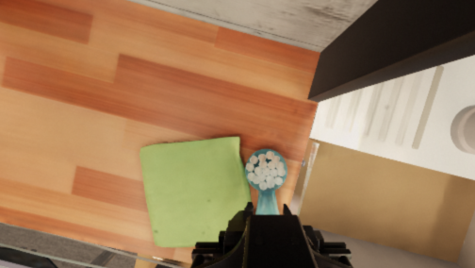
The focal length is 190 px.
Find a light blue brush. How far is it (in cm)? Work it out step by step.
Position in the image: (264, 162)
Opposite edges: (248, 181), (284, 181)
Apparent size = 284 - 248 = 36 px
True size: about 3.4 cm
Distance = focal length * true size / apparent size = 190 * 3.4 / 36 = 17.9 cm
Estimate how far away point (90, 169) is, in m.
0.187
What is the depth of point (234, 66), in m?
0.181
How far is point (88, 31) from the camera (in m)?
0.177
